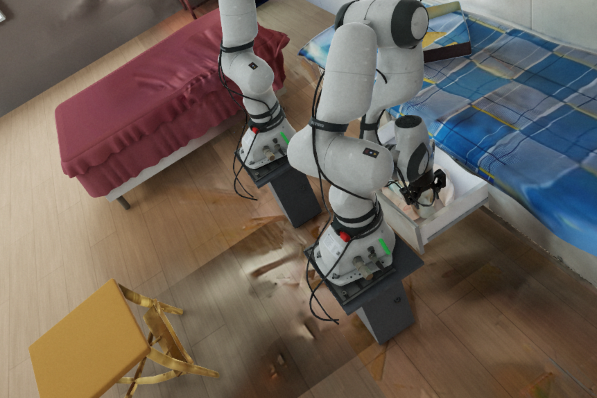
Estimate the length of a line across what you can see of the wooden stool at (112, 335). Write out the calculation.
Real size ~ 37.9 cm
Edge pixels: (98, 289), (132, 396)
Apparent size = sqrt((132 - 98)**2 + (396 - 289)**2) = 112 px
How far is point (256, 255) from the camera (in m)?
1.856
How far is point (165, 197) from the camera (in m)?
2.332
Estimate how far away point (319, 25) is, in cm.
294.6
